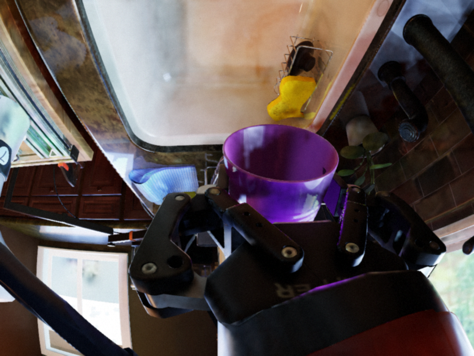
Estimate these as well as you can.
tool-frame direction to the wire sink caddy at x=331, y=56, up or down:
Up.
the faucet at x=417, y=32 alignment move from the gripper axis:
Right: 9 in, up: 6 in.
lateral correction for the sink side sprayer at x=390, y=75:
Right.
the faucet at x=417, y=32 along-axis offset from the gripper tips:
4 in.
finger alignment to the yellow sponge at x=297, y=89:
Right: 4 in, up: 2 in.
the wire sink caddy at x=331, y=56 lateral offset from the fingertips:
Right: 6 in.
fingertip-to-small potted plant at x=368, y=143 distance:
11 in.
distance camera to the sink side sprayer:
11 in.
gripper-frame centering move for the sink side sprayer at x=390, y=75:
Right: 9 in, up: 4 in.
